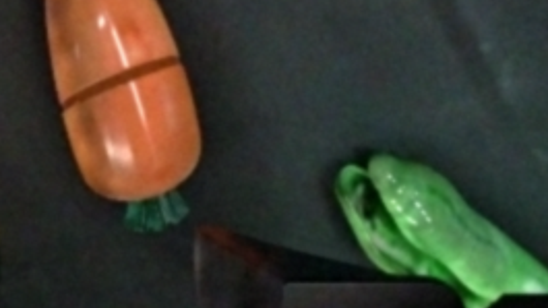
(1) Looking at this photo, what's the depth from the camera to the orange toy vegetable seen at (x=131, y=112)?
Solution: 8.6 in
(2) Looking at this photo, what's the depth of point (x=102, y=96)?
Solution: 8.5 in
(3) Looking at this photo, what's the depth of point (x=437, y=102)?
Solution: 10.8 in
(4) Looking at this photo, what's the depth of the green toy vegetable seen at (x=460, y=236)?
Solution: 10.7 in
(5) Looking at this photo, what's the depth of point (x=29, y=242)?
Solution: 10.5 in
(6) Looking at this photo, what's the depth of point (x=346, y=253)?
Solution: 11.4 in
